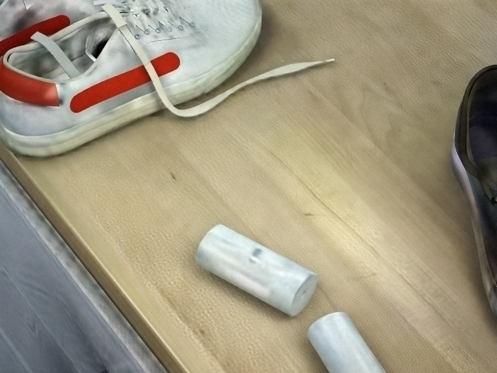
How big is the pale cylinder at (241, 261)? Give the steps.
Actual size ≈ 8.5 cm
Endpoints: (201, 240), (310, 298)
Size in the image = √((310 - 201)² + (298 - 240)²) = 123 px
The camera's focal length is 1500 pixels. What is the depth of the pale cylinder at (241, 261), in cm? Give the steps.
Distance = focal length · actual size / size in the image = 1500 · 8.5 / 123 = 103.7 cm
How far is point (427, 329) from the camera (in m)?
1.03
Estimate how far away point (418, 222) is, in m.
1.10
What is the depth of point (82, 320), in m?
1.15
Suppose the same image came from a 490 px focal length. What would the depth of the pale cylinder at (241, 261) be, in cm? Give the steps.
Distance = focal length · actual size / size in the image = 490 · 8.5 / 123 = 33.9 cm
